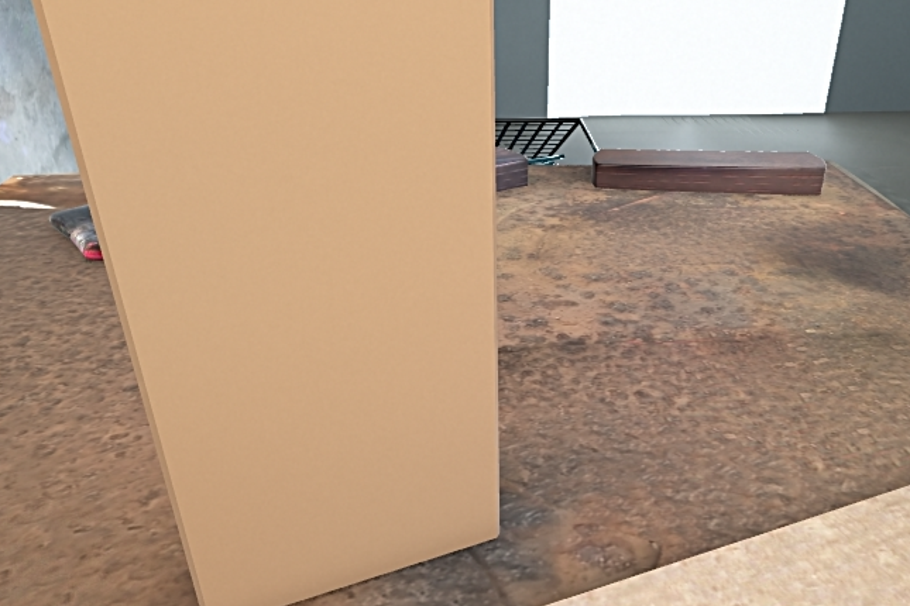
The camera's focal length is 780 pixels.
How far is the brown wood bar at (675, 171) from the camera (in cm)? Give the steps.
True size ≈ 20.5 cm
Endpoints: (591, 170), (825, 173)
Size in pixels = sqrt((825 - 591)^2 + (173 - 170)^2) = 234 px
Depth = focal length * true size / size in pixels = 780 * 20.5 / 234 = 68.3 cm
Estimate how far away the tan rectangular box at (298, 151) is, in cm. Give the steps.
True size ≈ 11.5 cm
Endpoints: (90, 209), (494, 97)
Size in pixels = sqrt((494 - 90)^2 + (209 - 97)^2) = 419 px
Depth = focal length * true size / size in pixels = 780 * 11.5 / 419 = 21.4 cm
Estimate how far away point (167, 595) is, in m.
0.30
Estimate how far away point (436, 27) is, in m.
0.22
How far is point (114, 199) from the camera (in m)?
0.20
